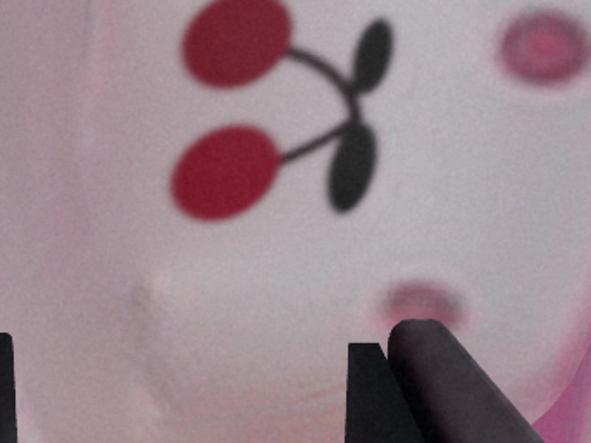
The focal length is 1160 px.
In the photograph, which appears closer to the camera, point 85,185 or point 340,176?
point 85,185

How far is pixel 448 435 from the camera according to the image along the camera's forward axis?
60 millimetres

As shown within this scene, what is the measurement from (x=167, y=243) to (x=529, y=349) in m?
0.067

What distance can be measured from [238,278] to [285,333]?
0.012 metres

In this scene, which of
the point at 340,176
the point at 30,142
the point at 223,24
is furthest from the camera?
the point at 340,176

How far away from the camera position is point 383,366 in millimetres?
72

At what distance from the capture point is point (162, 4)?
6.87 inches

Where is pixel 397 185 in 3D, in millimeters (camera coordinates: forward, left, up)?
(210, -18, 6)

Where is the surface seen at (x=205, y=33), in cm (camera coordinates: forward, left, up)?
(18.0, 1.4, 2.9)

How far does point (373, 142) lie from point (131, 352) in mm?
58

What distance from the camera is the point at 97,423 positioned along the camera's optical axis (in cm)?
16.3

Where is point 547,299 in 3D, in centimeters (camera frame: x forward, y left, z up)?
(20.6, -4.4, -1.4)

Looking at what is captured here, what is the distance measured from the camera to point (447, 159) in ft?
0.683

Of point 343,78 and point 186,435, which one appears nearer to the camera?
point 186,435

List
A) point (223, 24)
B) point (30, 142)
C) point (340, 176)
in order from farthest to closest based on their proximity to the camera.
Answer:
point (340, 176), point (223, 24), point (30, 142)

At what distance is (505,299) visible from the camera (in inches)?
8.22

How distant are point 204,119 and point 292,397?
0.047m

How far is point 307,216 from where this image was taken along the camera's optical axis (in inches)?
7.85

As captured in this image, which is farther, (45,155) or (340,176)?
(340,176)

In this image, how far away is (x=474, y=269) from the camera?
21.1cm

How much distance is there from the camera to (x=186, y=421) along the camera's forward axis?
0.578ft

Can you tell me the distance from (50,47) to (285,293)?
6.1 cm
